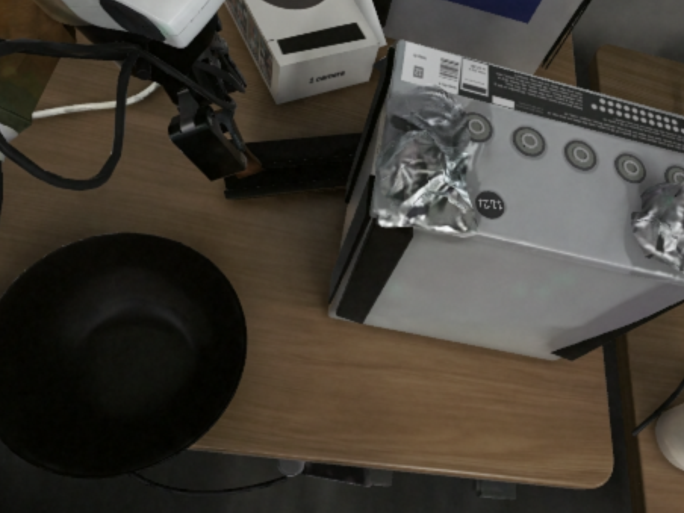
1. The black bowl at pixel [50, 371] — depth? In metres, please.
0.437
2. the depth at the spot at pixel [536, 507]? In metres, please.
1.039
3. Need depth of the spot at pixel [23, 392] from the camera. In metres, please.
0.411
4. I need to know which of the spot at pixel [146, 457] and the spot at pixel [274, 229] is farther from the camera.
spot at pixel [274, 229]
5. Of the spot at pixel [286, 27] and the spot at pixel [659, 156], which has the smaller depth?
spot at pixel [659, 156]
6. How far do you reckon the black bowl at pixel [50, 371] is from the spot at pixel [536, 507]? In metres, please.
0.932
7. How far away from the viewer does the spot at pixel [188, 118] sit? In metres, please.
0.355
